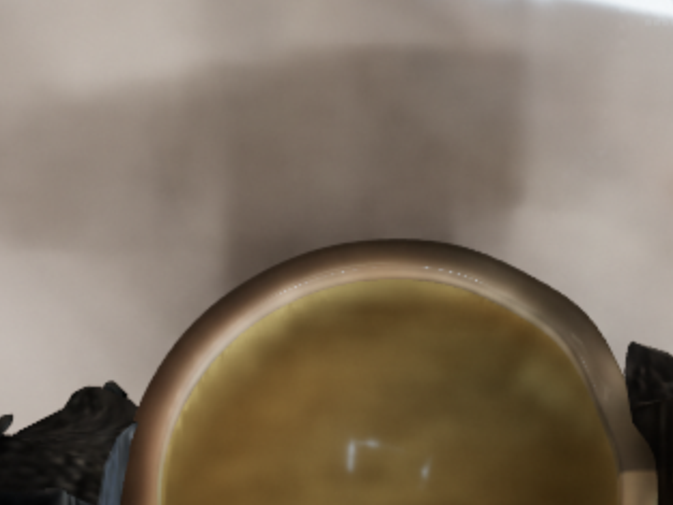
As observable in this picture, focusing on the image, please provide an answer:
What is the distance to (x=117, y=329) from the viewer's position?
6.80 inches

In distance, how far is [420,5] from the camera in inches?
6.12

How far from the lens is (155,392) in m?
0.140

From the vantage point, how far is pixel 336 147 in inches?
6.41

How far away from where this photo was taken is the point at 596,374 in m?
0.140

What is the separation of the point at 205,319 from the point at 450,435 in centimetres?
3.2

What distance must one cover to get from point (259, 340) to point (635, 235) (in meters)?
0.044

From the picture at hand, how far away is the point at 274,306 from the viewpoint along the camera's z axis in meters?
0.145

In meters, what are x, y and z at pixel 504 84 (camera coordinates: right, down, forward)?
(0.016, -0.016, 0.160)

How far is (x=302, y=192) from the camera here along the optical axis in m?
0.165

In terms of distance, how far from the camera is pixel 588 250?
171mm

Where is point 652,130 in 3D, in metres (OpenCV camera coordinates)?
(0.031, -0.012, 0.164)

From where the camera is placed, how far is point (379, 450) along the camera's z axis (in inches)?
6.49

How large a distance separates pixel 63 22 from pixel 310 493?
0.164 ft

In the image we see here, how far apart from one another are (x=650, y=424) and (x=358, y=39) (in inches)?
1.81

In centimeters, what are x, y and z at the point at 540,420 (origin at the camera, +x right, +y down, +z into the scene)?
(1.9, 1.5, 15.4)
